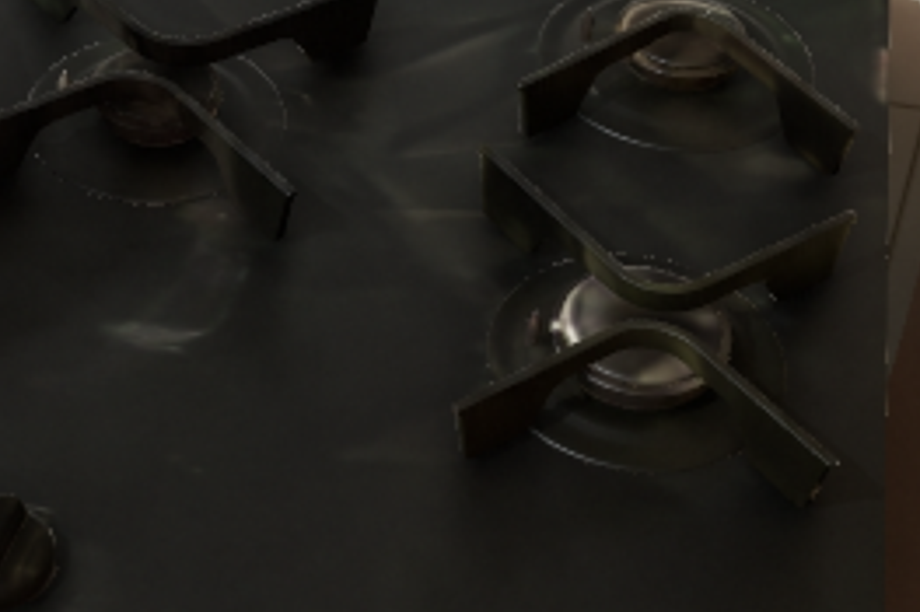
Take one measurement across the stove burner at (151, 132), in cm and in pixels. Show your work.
Actual size ≈ 4.6 cm
Edges: (98, 117), (184, 141)
Apparent size = √((184 − 98)² + (141 − 117)²) = 89 px
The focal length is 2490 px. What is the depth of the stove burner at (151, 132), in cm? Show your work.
Distance = focal length × actual size / apparent size = 2490 × 4.6 / 89 = 128.7 cm
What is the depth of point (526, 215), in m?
1.254
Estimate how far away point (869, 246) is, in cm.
130.6
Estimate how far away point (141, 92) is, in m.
1.280
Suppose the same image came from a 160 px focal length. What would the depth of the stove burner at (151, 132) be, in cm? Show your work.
Distance = focal length × actual size / apparent size = 160 × 4.6 / 89 = 8.3 cm
